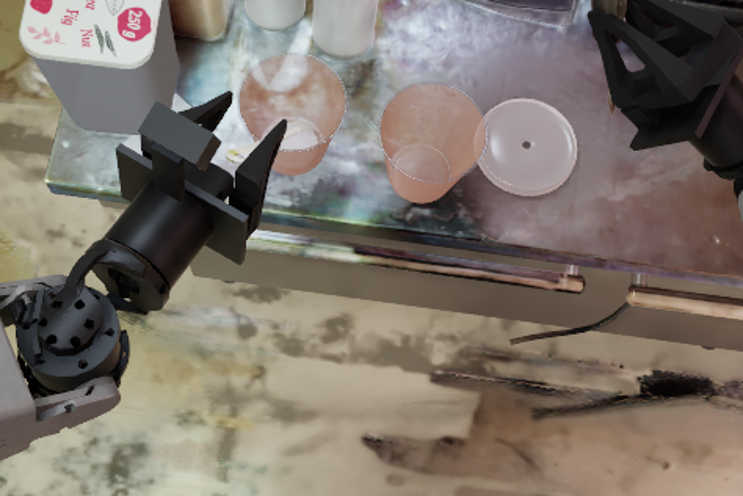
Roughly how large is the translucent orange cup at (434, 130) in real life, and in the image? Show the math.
True size ≈ 9.8 cm
Endpoints: (387, 171), (472, 98)
Size in pixels = sqrt((472 - 387)^2 + (171 - 98)^2) = 112 px
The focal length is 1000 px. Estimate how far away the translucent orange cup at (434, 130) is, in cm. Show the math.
Depth = focal length * true size / size in pixels = 1000 * 9.8 / 112 = 87.5 cm
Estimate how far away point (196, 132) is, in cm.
60.3
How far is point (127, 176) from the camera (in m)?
0.694
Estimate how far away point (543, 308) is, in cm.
173.3
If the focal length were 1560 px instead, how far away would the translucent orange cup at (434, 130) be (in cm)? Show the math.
Depth = focal length * true size / size in pixels = 1560 * 9.8 / 112 = 136.5 cm
